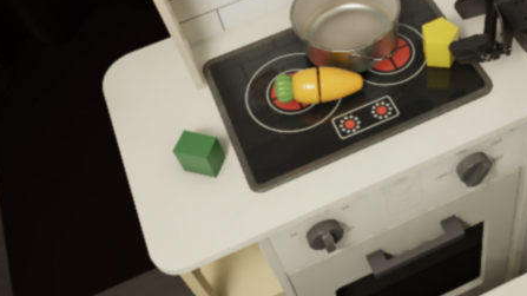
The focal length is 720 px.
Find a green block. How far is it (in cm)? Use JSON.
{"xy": [203, 152], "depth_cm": 70.8}
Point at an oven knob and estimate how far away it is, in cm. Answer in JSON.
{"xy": [472, 172], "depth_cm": 78.2}
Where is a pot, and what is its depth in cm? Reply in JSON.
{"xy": [354, 33], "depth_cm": 82.6}
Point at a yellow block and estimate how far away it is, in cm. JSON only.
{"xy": [433, 50], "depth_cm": 76.5}
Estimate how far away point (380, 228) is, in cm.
81.7
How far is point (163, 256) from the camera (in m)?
0.688
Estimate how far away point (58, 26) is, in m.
1.589
